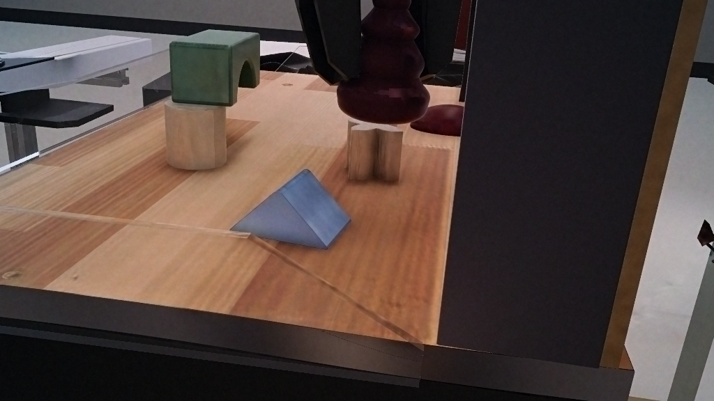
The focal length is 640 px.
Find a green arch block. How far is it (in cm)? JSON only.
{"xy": [216, 67], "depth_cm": 30.0}
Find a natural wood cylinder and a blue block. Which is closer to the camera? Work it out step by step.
Natural wood cylinder: at (194, 128), depth ≈ 30.2 cm
Blue block: at (279, 219), depth ≈ 23.8 cm
Depths: 23.8 < 30.2
Closer: blue block
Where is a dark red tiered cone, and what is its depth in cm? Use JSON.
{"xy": [398, 58], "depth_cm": 21.7}
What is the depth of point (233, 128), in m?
0.385
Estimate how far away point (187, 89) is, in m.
0.305
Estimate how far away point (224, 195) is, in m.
0.281
